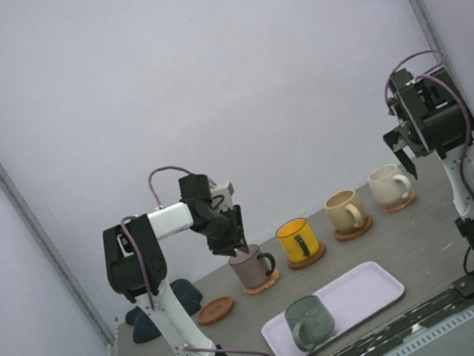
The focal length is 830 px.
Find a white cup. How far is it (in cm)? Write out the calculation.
Location: (391, 193)
Edge pixels: (380, 166), (399, 203)
Size in pixels = √((399 − 380)² + (203 − 166)²) = 42 px
True size ≈ 11.2 cm
Distance from the camera = focal length × true size ÷ size in pixels = 830 × 11.2 ÷ 42 = 221.3 cm
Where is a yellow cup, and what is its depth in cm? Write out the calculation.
Location: (301, 245)
Edge pixels: (283, 248), (312, 233)
Size in pixels = √((312 − 283)² + (248 − 233)²) = 33 px
True size ≈ 8.3 cm
Distance from the camera = focal length × true size ÷ size in pixels = 830 × 8.3 ÷ 33 = 208.8 cm
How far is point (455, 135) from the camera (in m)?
1.426
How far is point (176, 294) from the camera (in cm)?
226.0
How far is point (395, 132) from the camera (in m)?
1.843
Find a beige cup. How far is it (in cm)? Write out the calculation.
Location: (341, 207)
Edge pixels: (336, 192), (355, 230)
Size in pixels = √((355 − 336)² + (230 − 192)²) = 42 px
True size ≈ 11.3 cm
Distance from the camera = focal length × true size ÷ size in pixels = 830 × 11.3 ÷ 42 = 223.3 cm
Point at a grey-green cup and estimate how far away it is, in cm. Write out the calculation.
Location: (312, 323)
Edge pixels: (295, 300), (322, 343)
Size in pixels = √((322 − 295)² + (343 − 300)²) = 51 px
True size ≈ 10.9 cm
Distance from the camera = focal length × true size ÷ size in pixels = 830 × 10.9 ÷ 51 = 177.4 cm
